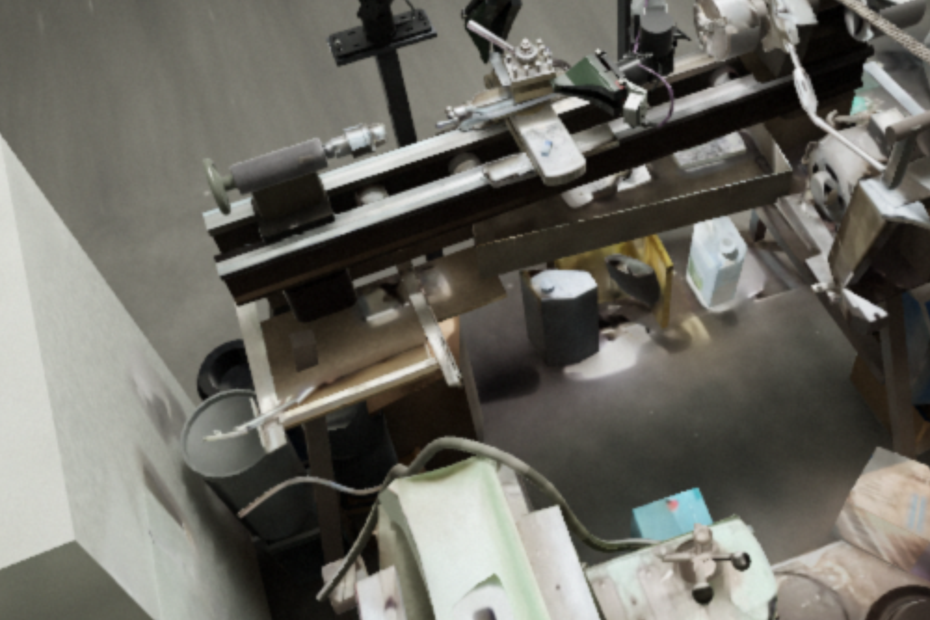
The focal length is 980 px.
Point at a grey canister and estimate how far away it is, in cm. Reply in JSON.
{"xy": [570, 339], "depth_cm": 270.1}
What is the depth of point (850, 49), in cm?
191.2
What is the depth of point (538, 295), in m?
2.543
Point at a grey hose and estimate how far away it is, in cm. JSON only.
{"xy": [568, 516], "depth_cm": 153.4}
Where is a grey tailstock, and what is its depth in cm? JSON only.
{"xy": [289, 207], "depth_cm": 166.9}
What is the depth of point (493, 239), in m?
1.913
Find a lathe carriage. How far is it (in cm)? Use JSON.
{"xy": [534, 112], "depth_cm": 176.9}
